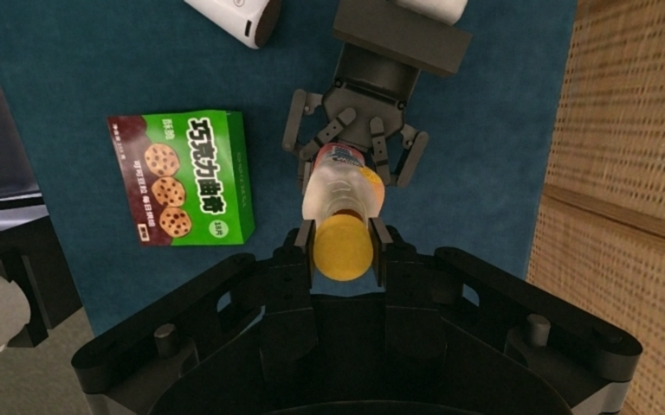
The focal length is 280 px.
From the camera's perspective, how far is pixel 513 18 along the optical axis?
12.88 inches

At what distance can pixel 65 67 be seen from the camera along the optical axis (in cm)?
34.8

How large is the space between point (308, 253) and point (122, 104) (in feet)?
1.264

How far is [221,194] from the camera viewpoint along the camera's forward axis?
33.9 centimetres

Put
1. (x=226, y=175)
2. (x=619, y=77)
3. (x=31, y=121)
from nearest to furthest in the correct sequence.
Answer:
(x=226, y=175)
(x=31, y=121)
(x=619, y=77)

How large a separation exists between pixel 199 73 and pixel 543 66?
42.4cm

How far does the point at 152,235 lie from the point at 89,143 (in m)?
0.158

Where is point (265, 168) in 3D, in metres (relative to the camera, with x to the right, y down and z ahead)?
(-0.092, -0.054, 0.384)

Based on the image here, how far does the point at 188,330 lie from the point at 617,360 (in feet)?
0.351

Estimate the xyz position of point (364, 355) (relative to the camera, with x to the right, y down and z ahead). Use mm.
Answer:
(7, 34, 64)

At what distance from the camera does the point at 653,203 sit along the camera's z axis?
0.570 m

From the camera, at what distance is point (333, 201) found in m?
0.189

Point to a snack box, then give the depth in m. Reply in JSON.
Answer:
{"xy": [201, 175], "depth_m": 0.332}

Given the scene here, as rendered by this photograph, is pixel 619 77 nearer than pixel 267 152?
No

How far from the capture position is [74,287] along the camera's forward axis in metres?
0.514

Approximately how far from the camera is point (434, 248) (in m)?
0.419

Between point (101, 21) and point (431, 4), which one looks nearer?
point (431, 4)

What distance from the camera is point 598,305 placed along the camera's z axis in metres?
0.739
